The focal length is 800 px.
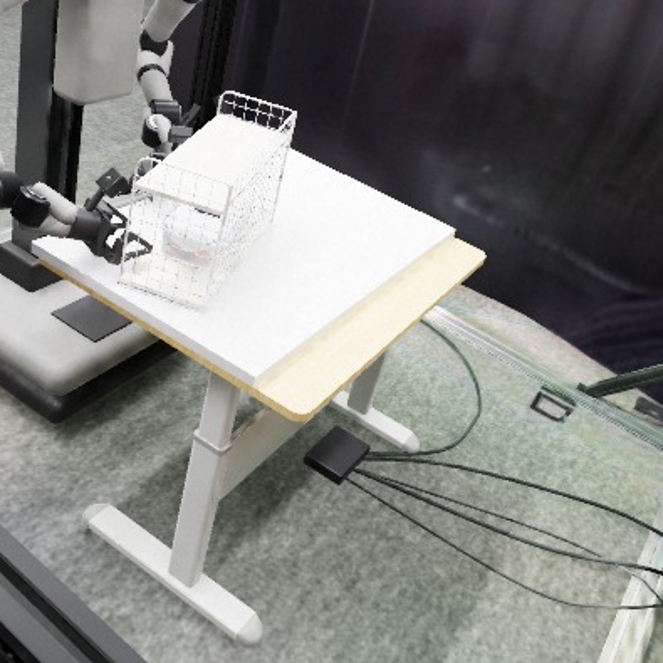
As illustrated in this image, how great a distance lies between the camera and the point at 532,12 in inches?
95.56

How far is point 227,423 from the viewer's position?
1.39m

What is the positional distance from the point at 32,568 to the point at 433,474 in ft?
5.52

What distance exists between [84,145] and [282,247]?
1.87m

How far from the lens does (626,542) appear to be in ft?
6.77

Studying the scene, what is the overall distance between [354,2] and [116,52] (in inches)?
54.97

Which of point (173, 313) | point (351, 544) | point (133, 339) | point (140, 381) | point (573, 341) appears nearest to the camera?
point (173, 313)

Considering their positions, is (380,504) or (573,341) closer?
(380,504)

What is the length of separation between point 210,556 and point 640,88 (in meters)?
1.80

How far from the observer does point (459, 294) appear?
2.88 meters

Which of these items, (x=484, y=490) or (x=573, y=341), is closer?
(x=484, y=490)

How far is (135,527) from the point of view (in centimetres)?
171.1

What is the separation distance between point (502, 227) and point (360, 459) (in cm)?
112.8

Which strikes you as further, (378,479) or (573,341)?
(573,341)

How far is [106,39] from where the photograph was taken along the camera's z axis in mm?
1614

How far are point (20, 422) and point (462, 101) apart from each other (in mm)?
1687

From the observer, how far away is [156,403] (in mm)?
2069

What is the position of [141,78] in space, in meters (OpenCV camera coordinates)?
(-0.431, -0.575, 1.778)

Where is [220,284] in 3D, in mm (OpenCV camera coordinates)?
(-195, -84, 1416)

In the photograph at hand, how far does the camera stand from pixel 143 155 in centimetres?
319.6

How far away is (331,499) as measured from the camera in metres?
1.95

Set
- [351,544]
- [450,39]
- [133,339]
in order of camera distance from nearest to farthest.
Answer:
[351,544]
[133,339]
[450,39]

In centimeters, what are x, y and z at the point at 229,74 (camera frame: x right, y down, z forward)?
(-42.3, -105.9, 322.6)
